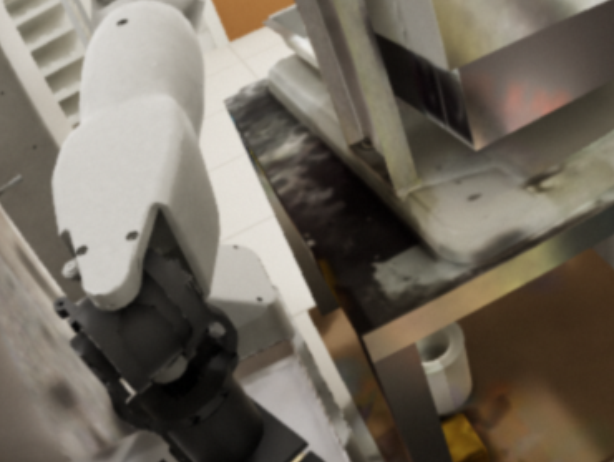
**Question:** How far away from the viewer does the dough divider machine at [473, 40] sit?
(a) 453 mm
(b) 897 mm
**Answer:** (a) 453 mm

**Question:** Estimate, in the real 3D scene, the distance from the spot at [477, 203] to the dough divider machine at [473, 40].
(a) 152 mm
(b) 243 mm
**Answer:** (a) 152 mm

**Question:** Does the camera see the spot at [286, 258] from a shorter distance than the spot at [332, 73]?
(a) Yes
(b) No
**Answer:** (b) No

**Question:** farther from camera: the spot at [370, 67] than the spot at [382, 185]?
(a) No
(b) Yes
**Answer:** (a) No

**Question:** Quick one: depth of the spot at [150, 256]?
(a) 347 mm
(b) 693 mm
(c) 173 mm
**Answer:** (a) 347 mm

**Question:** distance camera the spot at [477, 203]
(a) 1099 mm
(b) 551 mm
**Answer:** (b) 551 mm

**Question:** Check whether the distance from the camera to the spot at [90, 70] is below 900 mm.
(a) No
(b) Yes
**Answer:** (b) Yes

